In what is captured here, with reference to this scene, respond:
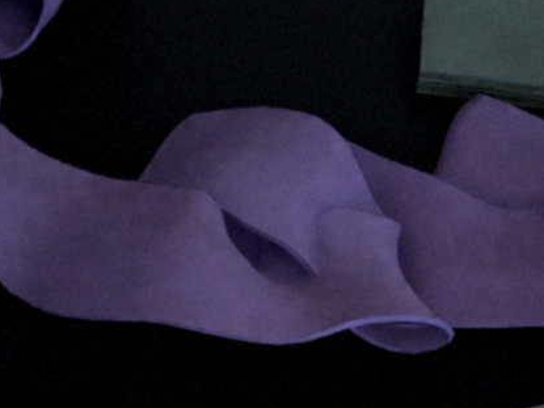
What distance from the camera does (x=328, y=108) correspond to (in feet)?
1.134

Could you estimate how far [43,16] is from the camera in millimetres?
335

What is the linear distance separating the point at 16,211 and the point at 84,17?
12.0 centimetres

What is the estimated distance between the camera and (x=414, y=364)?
27.4cm

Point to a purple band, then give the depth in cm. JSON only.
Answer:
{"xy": [289, 198], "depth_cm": 27.5}

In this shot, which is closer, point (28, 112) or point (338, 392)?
point (338, 392)

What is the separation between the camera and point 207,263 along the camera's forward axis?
0.245 meters

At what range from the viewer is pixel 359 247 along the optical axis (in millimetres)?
273

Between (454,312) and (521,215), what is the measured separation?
0.042 meters

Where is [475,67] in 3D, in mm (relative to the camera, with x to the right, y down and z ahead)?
(59, -39, 351)

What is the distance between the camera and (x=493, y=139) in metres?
0.327

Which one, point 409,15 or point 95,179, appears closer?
point 95,179

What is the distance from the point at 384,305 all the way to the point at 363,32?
0.146 meters

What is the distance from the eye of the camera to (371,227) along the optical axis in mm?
280

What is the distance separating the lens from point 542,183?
0.311 m

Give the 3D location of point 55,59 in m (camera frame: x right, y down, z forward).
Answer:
(-0.064, -0.043, 0.355)

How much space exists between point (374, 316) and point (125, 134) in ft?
0.378

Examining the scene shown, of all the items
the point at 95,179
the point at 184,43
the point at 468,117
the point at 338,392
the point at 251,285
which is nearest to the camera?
the point at 251,285
